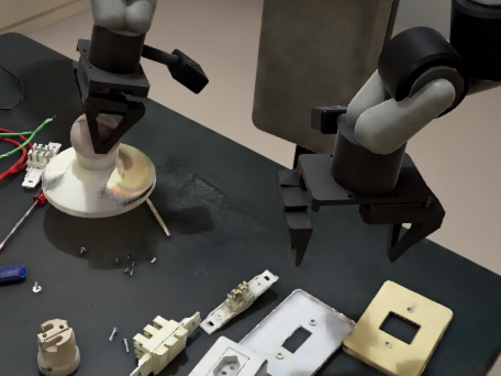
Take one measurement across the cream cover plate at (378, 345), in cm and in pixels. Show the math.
Actual size: about 8.3 cm
Opposite edges: (363, 312), (434, 350)
Size in pixels = sqrt((434 - 363)^2 + (350 - 312)^2) = 81 px
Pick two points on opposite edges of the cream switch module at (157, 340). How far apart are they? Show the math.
Actual size: about 4.3 cm
Opposite edges: (145, 326), (173, 358)
Size in pixels = sqrt((173 - 145)^2 + (358 - 326)^2) = 43 px
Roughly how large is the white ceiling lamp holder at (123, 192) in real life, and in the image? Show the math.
Actual size: about 13.7 cm
Opposite edges: (41, 186), (155, 176)
Size in pixels = sqrt((155 - 41)^2 + (186 - 176)^2) = 114 px
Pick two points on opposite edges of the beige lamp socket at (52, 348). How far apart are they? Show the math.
Actual size: about 3.9 cm
Opposite edges: (38, 348), (78, 348)
Size in pixels = 78 - 38 = 40 px
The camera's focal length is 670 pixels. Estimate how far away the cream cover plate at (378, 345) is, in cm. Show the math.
Depth = focal length * actual size / size in pixels = 670 * 8.3 / 81 = 68.7 cm
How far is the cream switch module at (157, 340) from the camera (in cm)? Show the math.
Depth = focal length * actual size / size in pixels = 670 * 4.3 / 43 = 67.0 cm
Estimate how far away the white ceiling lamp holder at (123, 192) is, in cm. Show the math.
Depth = focal length * actual size / size in pixels = 670 * 13.7 / 114 = 80.5 cm
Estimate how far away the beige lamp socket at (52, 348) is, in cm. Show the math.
Depth = focal length * actual size / size in pixels = 670 * 3.9 / 40 = 65.3 cm
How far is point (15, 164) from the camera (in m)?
0.912
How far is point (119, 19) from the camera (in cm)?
69.4
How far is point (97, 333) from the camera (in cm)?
71.1
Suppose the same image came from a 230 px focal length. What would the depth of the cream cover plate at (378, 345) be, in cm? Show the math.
Depth = focal length * actual size / size in pixels = 230 * 8.3 / 81 = 23.6 cm
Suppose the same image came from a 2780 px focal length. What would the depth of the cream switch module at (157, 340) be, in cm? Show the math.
Depth = focal length * actual size / size in pixels = 2780 * 4.3 / 43 = 278.0 cm
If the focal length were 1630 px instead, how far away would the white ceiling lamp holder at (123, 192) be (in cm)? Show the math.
Depth = focal length * actual size / size in pixels = 1630 * 13.7 / 114 = 195.9 cm
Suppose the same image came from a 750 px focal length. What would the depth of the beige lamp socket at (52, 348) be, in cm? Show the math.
Depth = focal length * actual size / size in pixels = 750 * 3.9 / 40 = 73.1 cm
